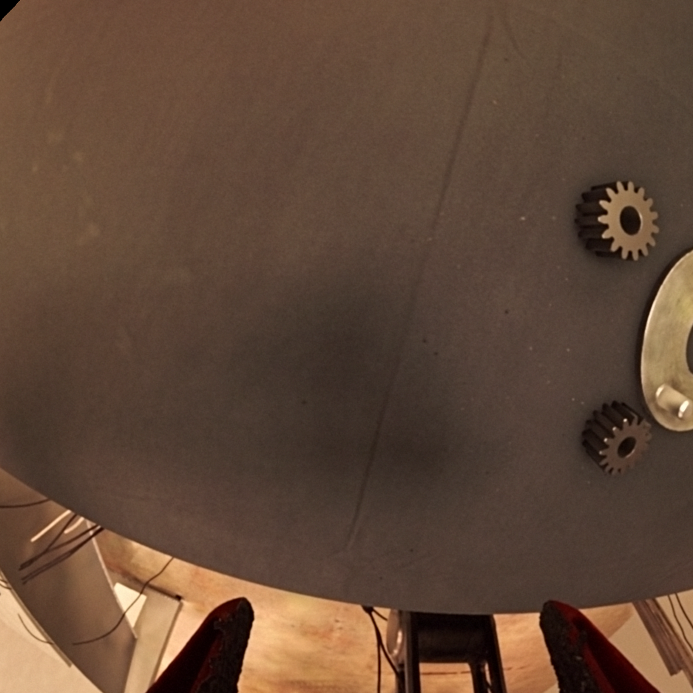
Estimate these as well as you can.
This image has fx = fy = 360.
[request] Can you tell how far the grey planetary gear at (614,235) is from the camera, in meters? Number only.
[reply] 0.137
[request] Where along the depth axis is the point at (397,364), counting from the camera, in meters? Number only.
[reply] 0.190
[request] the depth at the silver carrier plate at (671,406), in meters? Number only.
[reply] 0.157
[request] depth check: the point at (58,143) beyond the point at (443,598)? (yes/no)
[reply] No
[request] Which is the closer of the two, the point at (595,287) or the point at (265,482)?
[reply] point at (595,287)
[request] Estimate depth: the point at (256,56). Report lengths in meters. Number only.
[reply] 0.151
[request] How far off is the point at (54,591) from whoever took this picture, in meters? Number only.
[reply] 0.690
